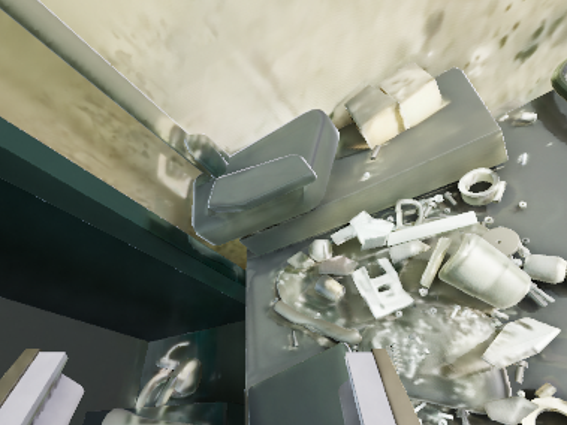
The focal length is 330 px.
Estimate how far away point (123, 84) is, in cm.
28.0
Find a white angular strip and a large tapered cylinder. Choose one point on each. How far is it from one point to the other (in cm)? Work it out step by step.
White angular strip: pixel (516, 332), depth ≈ 18.7 cm
Large tapered cylinder: pixel (492, 282), depth ≈ 19.0 cm
Difference across the image ≈ 3.1 cm
Depth difference = 19.0 − 18.7 = 0.3 cm
Total distance = √(difference across the image² + depth difference²) = √(3.1² + 0.3²) = 3.1 cm
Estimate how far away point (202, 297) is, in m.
0.501
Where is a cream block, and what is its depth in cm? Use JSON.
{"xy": [403, 84], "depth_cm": 27.9}
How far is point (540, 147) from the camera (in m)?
0.243
